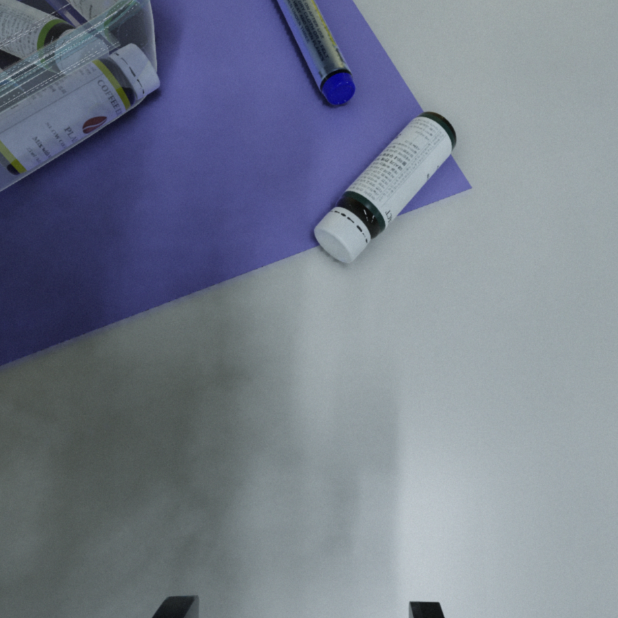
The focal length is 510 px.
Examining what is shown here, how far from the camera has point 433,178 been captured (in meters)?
0.236

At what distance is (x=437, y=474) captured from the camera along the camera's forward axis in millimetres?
195

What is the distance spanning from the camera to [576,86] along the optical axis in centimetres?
25.6

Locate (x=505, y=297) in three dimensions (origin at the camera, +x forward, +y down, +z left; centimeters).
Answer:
(21.8, -0.5, -8.7)

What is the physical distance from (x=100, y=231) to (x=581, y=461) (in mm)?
223

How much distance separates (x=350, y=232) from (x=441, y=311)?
5.4cm

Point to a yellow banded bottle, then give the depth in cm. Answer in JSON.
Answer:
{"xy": [34, 156], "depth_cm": 22.1}

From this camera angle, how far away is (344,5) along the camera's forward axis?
27.1 centimetres

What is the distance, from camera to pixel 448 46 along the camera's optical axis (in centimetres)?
26.4

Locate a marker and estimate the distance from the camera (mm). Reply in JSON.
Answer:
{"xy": [338, 79], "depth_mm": 233}

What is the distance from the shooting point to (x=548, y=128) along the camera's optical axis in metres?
0.247

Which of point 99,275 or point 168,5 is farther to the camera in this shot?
point 168,5

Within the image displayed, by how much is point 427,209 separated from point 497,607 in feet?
0.533

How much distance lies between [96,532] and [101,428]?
0.118ft

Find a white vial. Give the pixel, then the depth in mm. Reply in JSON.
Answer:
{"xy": [422, 143], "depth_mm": 213}

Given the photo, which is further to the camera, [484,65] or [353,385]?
[484,65]

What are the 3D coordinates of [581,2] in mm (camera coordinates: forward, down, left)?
(275, -177, -158)

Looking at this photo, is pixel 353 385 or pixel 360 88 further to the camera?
pixel 360 88

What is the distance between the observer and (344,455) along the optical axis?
0.648ft

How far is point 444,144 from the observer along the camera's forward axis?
0.713 ft
